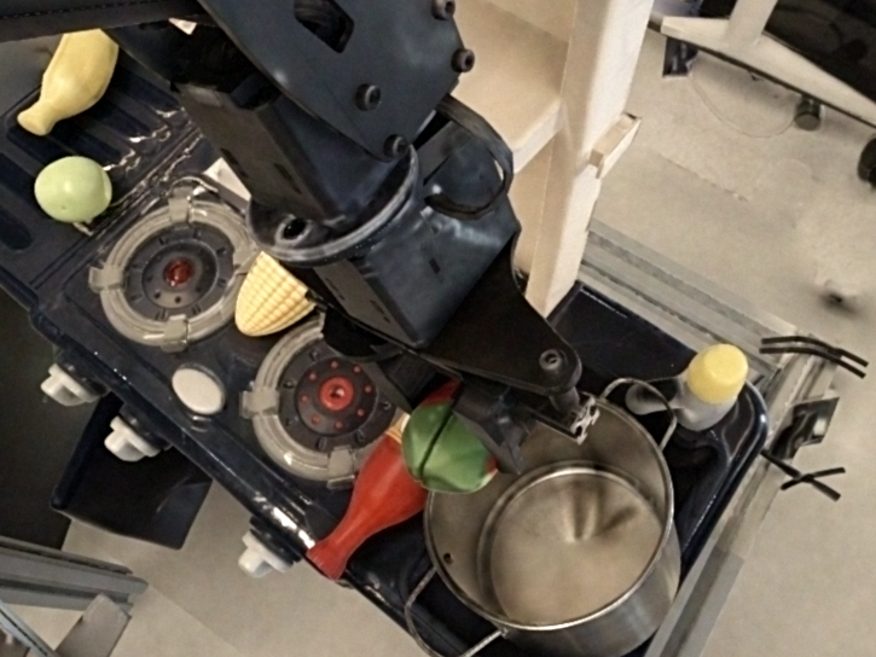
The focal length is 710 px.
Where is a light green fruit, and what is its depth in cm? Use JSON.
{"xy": [77, 193], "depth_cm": 36.7}
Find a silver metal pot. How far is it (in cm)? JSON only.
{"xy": [598, 512], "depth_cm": 32.8}
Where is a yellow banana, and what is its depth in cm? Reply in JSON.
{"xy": [82, 62], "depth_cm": 40.7}
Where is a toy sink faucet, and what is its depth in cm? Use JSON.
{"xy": [714, 379], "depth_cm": 29.3}
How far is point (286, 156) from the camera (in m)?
0.124
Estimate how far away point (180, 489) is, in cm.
49.5
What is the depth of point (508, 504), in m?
0.343
